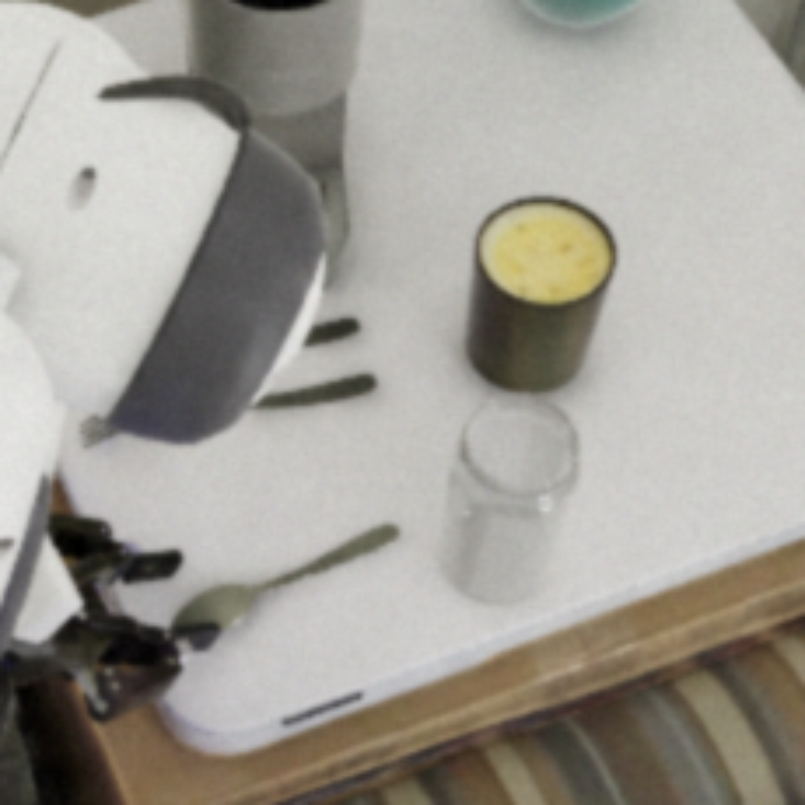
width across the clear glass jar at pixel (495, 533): 7 cm.
